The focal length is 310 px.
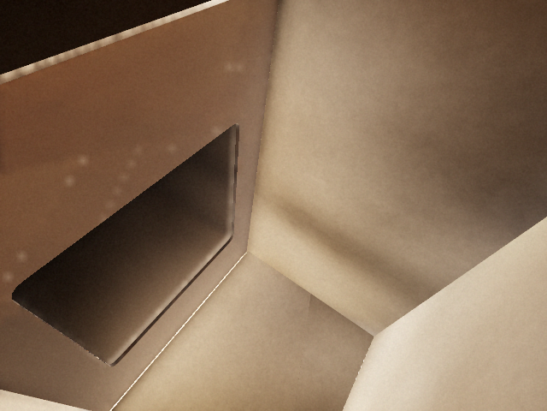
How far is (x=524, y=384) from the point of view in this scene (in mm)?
157

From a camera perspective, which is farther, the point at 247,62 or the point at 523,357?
the point at 247,62

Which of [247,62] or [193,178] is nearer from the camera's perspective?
[247,62]

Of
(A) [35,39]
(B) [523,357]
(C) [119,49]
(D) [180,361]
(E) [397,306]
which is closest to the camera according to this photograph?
(A) [35,39]

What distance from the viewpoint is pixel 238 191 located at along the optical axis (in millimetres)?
364

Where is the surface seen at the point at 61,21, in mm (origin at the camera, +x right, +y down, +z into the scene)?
(-83, -72, 120)

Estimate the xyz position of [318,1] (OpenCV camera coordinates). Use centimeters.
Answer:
(3.3, -14.8, 22.1)

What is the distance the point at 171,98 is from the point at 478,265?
299mm

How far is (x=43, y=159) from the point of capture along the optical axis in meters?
0.14

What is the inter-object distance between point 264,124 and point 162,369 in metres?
0.35

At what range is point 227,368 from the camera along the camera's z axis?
0.43 metres

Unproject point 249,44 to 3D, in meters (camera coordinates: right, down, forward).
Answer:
(-0.019, -0.122, 0.232)

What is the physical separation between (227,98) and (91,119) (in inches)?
4.53

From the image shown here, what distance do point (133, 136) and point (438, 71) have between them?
0.20 meters

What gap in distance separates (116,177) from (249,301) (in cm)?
35.2

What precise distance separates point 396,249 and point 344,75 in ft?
0.63

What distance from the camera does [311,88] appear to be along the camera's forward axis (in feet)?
0.88

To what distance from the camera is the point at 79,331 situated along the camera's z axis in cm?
24.6

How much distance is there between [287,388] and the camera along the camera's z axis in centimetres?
42.3

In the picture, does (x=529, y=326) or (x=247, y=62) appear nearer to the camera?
(x=529, y=326)

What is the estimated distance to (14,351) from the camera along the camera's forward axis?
0.628 ft

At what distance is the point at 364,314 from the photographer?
1.501 ft

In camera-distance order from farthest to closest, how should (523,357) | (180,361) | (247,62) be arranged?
1. (180,361)
2. (247,62)
3. (523,357)
